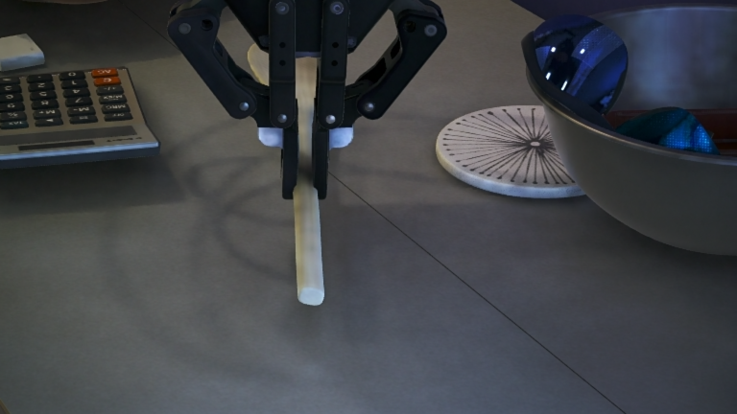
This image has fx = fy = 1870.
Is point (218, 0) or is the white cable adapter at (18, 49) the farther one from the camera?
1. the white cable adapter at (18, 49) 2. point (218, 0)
1.
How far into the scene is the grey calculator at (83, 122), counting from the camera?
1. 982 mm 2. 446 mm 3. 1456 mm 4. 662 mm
1.
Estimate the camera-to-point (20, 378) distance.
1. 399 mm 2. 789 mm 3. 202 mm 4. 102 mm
2.
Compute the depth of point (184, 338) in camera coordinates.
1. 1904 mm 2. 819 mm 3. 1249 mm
2.
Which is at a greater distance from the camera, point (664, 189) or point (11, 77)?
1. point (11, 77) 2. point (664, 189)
1.
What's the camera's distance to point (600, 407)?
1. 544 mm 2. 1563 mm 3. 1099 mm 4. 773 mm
4.
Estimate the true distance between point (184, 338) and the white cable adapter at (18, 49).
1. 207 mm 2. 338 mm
2.
